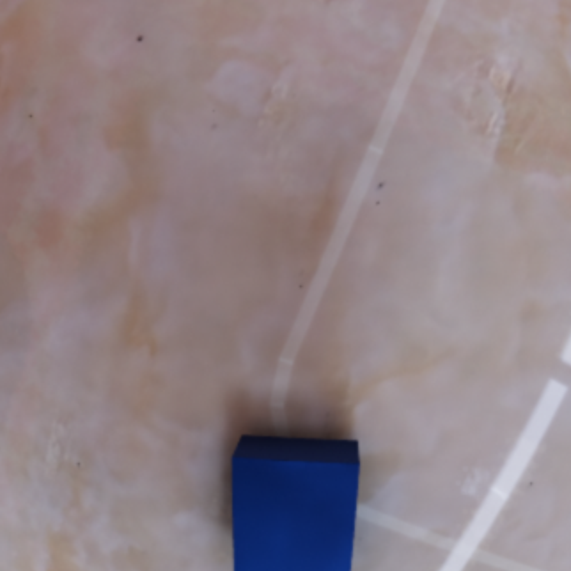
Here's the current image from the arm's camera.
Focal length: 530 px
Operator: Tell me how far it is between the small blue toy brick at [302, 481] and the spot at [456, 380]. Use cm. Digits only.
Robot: 4.9
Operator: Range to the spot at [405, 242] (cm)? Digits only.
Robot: 13.4
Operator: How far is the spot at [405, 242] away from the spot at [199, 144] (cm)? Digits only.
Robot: 5.9
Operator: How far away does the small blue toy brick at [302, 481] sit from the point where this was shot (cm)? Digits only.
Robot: 12.5
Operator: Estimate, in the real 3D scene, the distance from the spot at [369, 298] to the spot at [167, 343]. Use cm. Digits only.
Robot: 5.5
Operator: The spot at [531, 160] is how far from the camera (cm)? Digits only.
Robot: 12.9
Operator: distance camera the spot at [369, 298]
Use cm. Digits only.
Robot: 13.6
